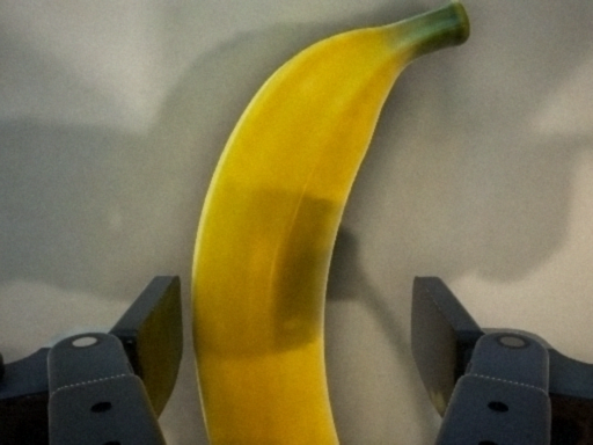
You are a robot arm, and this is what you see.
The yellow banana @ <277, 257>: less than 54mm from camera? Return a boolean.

false

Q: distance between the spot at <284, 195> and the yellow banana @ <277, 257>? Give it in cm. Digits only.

1.4

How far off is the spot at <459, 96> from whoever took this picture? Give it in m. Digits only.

0.150

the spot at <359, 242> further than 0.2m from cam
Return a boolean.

false

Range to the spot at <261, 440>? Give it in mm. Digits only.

132

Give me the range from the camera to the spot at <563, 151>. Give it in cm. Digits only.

15.3

